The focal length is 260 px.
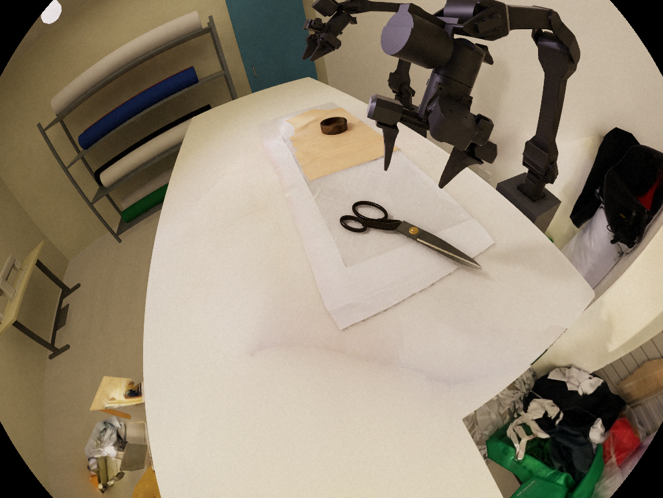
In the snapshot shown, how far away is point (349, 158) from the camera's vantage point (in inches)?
26.76

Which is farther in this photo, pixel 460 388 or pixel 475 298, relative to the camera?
pixel 475 298

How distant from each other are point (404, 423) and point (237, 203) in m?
0.610

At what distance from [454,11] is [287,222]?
0.495 metres

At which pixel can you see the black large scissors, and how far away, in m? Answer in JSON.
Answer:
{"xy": [462, 258], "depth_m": 0.399}

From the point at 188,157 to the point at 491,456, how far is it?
1.785 meters

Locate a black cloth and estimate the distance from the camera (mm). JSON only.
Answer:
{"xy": [568, 419], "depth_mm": 599}

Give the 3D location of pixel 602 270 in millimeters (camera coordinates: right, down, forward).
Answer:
(1168, 94, 663)

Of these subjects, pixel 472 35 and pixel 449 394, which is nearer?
pixel 472 35

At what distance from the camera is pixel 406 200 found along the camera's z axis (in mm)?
540

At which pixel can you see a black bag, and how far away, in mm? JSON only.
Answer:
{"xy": [619, 221], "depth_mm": 478}

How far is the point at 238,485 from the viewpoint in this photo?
0.775ft

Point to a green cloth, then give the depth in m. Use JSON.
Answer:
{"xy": [540, 449], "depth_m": 0.599}

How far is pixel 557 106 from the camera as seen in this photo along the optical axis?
306 mm

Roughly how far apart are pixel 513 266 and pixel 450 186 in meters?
0.250

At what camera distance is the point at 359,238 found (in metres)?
0.489

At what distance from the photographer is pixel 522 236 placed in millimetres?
432

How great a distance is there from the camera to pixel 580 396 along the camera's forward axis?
0.616 metres

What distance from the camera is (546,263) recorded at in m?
0.381

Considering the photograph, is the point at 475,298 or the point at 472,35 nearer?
the point at 472,35

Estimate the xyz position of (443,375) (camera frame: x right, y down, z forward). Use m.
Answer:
(0.157, 0.177, 0.309)
